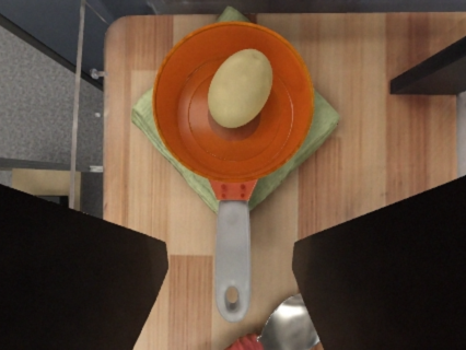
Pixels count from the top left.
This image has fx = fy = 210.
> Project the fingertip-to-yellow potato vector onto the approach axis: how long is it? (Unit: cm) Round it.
5cm
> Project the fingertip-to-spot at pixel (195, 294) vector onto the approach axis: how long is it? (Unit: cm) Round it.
5cm
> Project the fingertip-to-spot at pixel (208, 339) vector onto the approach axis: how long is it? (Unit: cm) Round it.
4cm
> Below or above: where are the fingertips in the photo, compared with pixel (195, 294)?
above
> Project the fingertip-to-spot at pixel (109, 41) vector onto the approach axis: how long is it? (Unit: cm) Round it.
11cm
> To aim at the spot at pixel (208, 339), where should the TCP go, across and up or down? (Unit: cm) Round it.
2cm left, then 10cm down
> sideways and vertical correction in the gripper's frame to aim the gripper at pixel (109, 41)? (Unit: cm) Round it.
9cm left, then 10cm up
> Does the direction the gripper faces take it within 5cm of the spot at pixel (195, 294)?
no
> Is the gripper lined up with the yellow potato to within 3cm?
no
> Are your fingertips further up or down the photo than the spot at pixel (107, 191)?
down
